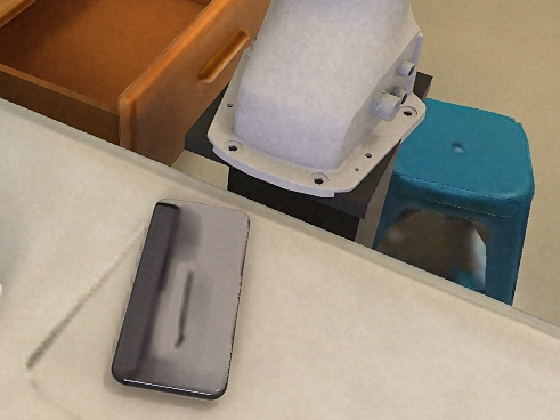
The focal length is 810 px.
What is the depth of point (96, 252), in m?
0.624
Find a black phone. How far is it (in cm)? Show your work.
Position in the image: (179, 326)
Edges: (131, 288), (238, 307)
Span in the image = sqrt((238 - 131)^2 + (307 - 288)^2) = 109 px
True span: about 7.7 cm
Depth = focal length * true span / span in the image = 810 * 7.7 / 109 = 57.2 cm
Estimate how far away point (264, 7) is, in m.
1.164
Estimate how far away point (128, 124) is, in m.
0.873
